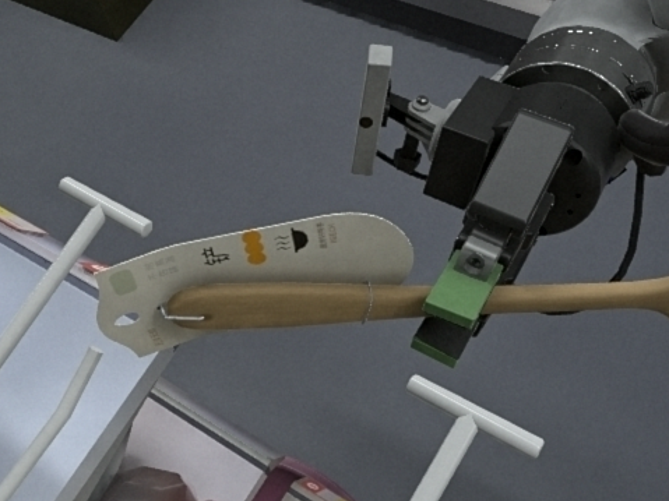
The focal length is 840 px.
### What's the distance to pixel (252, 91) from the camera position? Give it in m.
Its depth is about 1.85 m.

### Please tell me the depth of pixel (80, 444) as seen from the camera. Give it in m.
Around 0.52 m.

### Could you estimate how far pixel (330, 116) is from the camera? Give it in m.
About 1.80 m from the camera.

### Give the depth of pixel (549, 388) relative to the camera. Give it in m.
Roughly 1.47 m.

